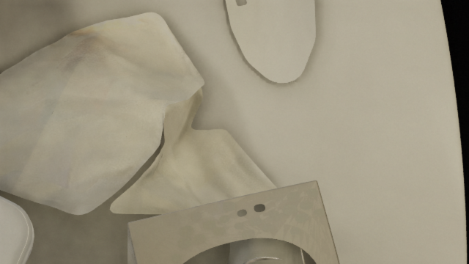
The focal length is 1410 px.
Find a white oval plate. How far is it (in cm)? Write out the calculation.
Pixel: (281, 58)
Endpoints: (237, 41), (314, 41)
Span in the image = 314 − 237 = 77 px
True span ≈ 5.2 cm
Distance from the camera = focal length × true span / span in the image = 1410 × 5.2 / 77 = 95.2 cm
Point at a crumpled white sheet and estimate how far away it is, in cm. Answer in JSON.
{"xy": [111, 60], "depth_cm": 91.1}
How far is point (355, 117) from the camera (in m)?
0.944
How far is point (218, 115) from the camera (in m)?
0.939
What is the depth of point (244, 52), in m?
0.947
